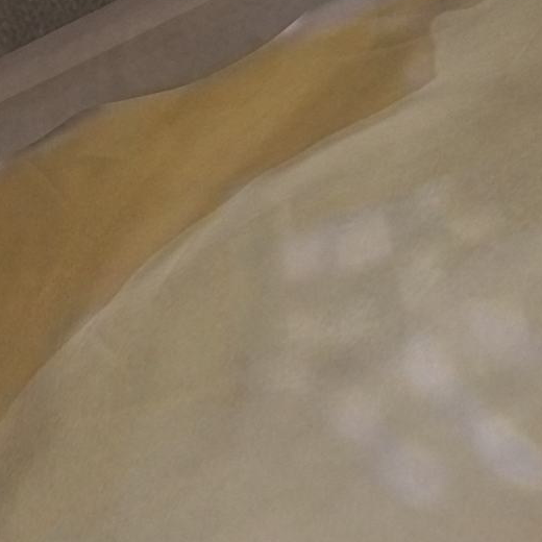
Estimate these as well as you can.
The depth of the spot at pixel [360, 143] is 13 in.
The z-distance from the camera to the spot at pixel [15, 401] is 12 in.
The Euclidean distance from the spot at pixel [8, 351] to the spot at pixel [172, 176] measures 4 in.
